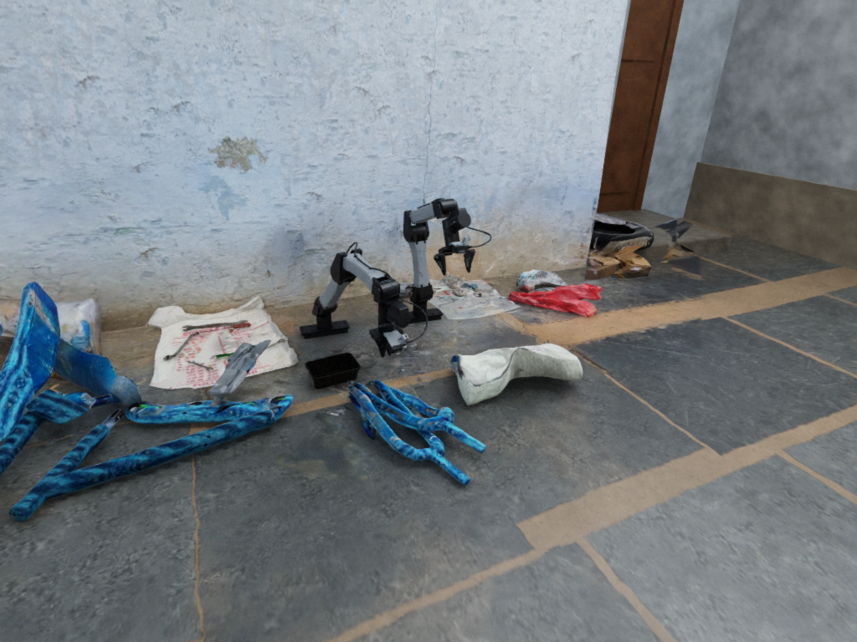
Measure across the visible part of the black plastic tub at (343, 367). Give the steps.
Actual size ≈ 17.5 cm
Edge pixels: (308, 376), (358, 364)
Size in the image = √((358 − 308)² + (376 − 364)²) = 51 px
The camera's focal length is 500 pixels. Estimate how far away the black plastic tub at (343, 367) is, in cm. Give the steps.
Distance from the camera = focal length × actual size ÷ size in the image = 500 × 17.5 ÷ 51 = 171.6 cm
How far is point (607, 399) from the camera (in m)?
1.69
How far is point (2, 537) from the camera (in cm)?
114.6
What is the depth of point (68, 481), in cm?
124.0
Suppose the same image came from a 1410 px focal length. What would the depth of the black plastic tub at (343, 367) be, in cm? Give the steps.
Distance from the camera = focal length × actual size ÷ size in the image = 1410 × 17.5 ÷ 51 = 483.8 cm
